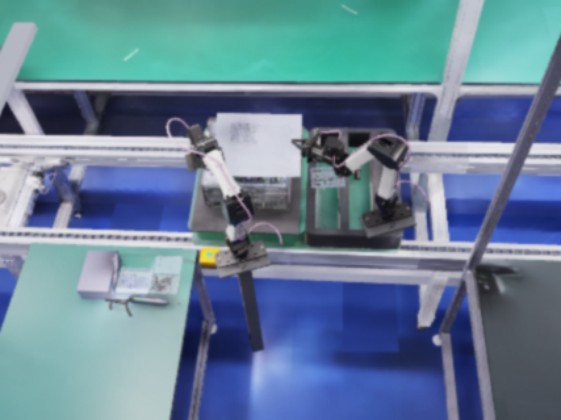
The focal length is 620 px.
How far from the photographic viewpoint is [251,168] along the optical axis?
242.5 centimetres

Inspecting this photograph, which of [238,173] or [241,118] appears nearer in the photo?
[238,173]

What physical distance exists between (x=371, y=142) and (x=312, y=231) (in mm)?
485

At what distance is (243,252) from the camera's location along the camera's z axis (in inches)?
94.00

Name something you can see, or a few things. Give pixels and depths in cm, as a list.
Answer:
- green pallet board (302,201): 263.5 cm
- grey case side panel (276,138): 251.9 cm
- plastic screw tray (339,183): 267.5 cm
- dark grey parts holder (310,236): 255.4 cm

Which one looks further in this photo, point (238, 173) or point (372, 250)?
point (372, 250)

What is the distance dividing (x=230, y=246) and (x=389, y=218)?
2.145 feet

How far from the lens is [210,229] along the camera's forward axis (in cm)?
255.8

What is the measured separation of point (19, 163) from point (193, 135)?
1.316 metres

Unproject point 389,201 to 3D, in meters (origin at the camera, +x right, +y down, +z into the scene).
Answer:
(0.421, -0.033, 2.399)

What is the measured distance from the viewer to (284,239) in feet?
8.576

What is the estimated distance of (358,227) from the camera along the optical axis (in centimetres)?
266.7

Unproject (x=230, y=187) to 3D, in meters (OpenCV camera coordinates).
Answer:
(-0.167, -0.077, 2.059)

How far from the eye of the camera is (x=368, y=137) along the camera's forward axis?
2.865 metres

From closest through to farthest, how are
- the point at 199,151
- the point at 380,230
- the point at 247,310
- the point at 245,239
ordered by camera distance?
the point at 199,151 → the point at 245,239 → the point at 380,230 → the point at 247,310

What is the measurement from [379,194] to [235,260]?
0.614 metres

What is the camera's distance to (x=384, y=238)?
252.5 cm

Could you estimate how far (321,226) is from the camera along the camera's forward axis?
267.8 centimetres
